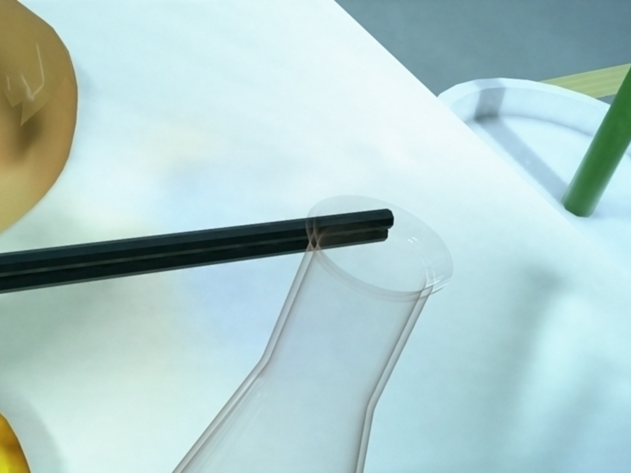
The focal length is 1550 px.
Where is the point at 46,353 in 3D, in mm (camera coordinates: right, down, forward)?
(-82, 36, 475)

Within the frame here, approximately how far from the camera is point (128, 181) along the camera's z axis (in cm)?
55.8

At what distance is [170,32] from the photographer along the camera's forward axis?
65.0 centimetres

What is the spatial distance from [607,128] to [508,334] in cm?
82.7

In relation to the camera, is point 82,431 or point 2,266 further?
point 82,431

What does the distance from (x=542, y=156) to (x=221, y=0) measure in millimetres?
824

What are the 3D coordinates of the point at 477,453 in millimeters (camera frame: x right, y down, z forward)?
(53, 70, 504)

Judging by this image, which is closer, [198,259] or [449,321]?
[198,259]

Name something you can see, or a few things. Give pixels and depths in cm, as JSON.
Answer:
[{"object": "conical flask", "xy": [361, 338], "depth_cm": 31.4}]

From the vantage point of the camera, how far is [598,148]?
136.7cm

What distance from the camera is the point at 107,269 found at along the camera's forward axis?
15.11 inches

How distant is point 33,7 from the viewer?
0.631 m

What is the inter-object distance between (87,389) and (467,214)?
20.2 centimetres

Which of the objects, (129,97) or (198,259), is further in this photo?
(129,97)

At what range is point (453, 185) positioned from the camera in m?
0.628

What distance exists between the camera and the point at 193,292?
521mm

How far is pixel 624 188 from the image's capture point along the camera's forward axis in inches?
57.94

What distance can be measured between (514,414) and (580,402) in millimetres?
30
